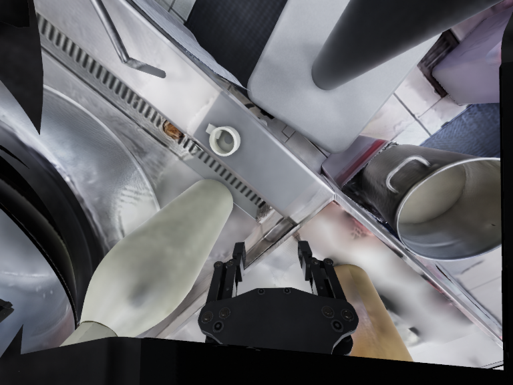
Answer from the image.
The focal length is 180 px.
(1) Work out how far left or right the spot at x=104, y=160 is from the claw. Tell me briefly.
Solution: 27.8 centimeters left to line up with the spot at x=104, y=160.
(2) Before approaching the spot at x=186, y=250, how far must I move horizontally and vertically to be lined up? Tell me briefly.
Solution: Roughly 8.8 centimeters left and 1.3 centimeters down.
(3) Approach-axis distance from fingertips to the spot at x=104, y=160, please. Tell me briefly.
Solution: Close to 15.6 centimeters.
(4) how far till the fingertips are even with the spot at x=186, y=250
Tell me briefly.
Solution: 0.6 centimeters ahead.
